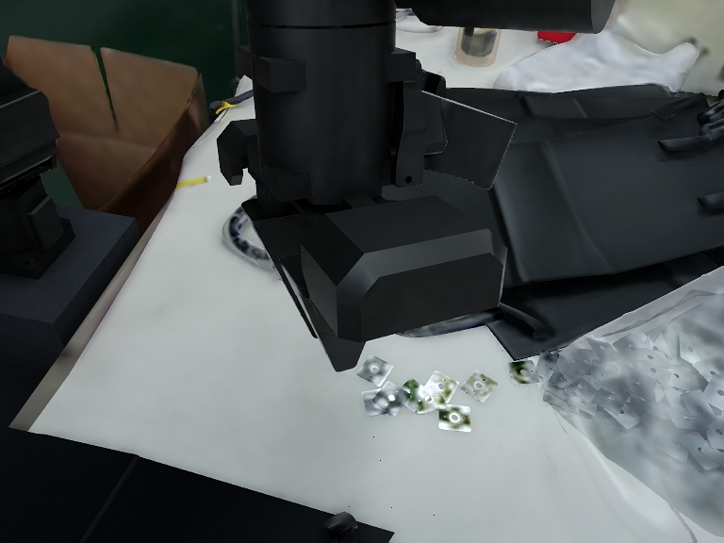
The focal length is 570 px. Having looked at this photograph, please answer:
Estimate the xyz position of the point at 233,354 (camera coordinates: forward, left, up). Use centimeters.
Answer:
(44.2, 9.9, -6.4)

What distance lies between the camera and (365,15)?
0.198 meters

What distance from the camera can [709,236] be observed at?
0.494m

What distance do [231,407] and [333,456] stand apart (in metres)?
0.082

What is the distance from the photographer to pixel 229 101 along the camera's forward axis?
71.2cm

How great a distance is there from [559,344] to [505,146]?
26.5 cm

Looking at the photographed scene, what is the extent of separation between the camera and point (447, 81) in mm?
824

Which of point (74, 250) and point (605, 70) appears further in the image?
point (605, 70)

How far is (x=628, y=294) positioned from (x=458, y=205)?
176mm

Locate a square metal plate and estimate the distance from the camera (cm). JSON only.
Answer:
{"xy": [478, 395], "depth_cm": 43.0}

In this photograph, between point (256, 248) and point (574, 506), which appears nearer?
point (574, 506)

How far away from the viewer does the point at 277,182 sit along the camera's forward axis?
0.217 meters

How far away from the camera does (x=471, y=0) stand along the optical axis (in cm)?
16.9

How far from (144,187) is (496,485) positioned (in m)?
0.720

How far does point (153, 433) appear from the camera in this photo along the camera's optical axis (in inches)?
15.34

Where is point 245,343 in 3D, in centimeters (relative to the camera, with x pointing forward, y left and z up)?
(45.1, 9.2, -5.7)

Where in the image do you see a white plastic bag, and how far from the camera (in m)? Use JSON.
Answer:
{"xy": [587, 71], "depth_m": 0.767}

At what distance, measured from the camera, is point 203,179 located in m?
0.605
